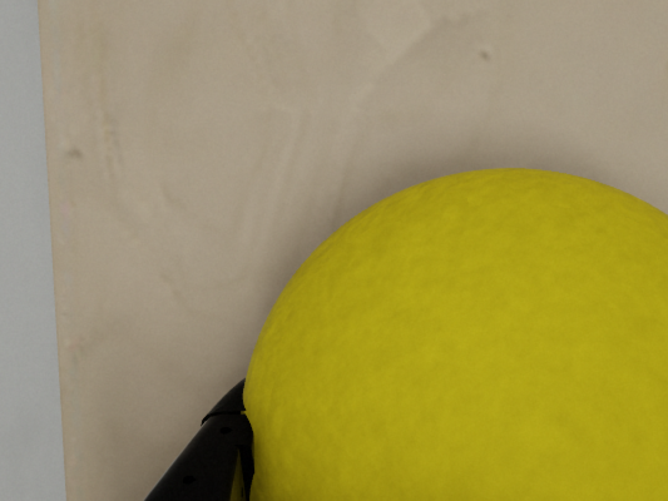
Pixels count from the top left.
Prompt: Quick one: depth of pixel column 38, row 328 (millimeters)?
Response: 178 millimeters.

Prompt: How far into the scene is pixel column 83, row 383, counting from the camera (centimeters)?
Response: 16.3 centimeters.

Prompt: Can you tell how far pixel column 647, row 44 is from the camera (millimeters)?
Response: 148 millimeters.

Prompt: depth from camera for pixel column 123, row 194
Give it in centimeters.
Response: 16.3 centimeters.

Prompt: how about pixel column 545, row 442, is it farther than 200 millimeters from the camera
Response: No.

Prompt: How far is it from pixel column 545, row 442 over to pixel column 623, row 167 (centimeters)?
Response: 7.3 centimeters.

